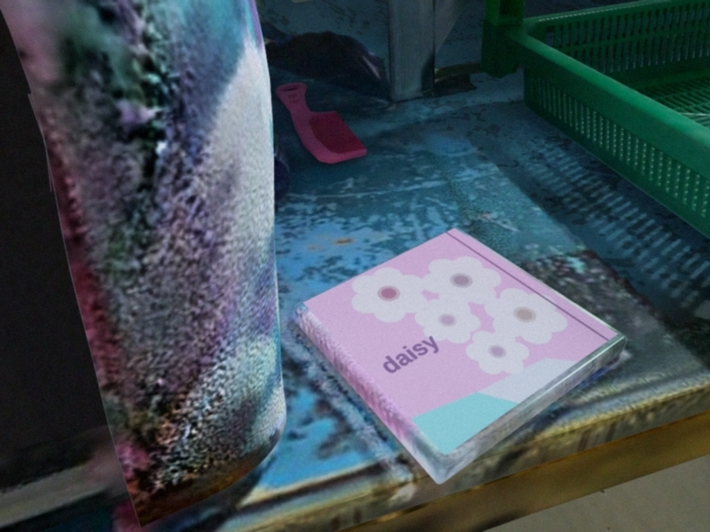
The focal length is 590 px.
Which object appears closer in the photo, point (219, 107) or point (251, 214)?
point (219, 107)

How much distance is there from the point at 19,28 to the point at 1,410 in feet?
0.54

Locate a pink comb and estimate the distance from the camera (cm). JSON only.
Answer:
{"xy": [326, 145], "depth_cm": 42.3}

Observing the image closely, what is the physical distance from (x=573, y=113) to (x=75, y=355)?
0.33 meters

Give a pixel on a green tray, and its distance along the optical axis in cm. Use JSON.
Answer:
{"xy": [626, 113], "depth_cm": 30.8}

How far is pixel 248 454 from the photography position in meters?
0.19

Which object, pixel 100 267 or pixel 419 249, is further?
pixel 419 249

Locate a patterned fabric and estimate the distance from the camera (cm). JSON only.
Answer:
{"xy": [197, 325], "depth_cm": 15.0}

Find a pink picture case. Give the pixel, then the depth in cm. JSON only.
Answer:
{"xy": [497, 348], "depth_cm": 24.3}

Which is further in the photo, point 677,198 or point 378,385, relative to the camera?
point 677,198

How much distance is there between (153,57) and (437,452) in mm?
156

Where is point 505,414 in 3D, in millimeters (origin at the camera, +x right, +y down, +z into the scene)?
(55, 55, 216)

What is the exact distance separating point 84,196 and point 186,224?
0.02m

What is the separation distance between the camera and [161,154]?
120 mm

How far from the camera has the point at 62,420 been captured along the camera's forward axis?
0.734 ft

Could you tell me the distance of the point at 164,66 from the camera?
0.359ft

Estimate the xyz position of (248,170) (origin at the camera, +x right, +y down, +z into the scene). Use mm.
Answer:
(-24, -22, 133)

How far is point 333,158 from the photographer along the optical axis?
40.4cm

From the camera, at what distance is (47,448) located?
8.88 inches

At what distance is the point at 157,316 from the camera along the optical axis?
0.14 m

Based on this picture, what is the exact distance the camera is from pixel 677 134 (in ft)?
0.91
